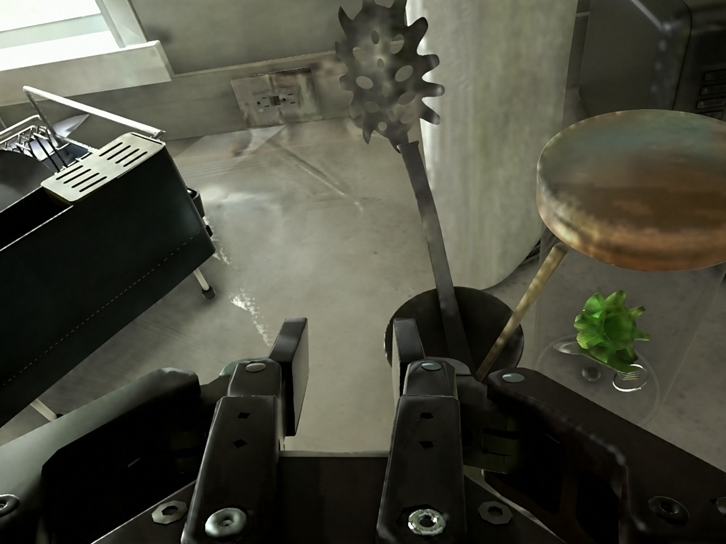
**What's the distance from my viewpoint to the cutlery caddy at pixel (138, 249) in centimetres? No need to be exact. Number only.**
48

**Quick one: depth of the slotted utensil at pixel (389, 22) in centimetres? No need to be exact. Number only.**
28

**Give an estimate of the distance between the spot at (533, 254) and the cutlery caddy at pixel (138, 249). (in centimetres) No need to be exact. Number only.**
40

